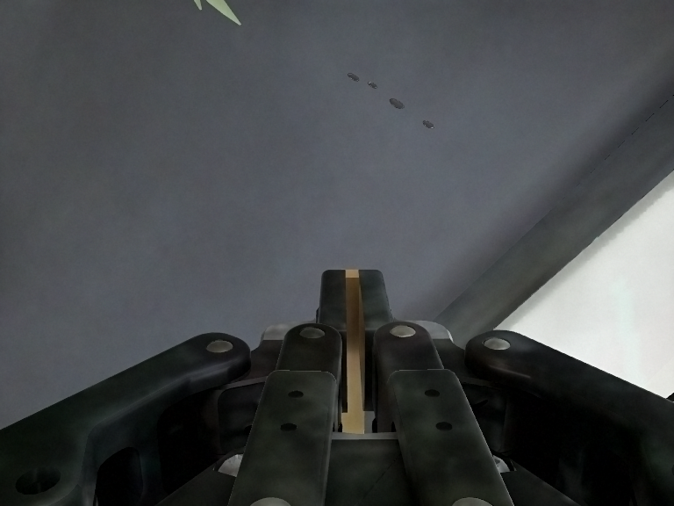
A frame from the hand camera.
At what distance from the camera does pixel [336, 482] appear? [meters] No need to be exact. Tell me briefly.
Estimated at 0.10 metres.
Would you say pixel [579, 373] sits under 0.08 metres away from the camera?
No.
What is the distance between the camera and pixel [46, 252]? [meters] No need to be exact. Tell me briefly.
About 0.28 metres from the camera.
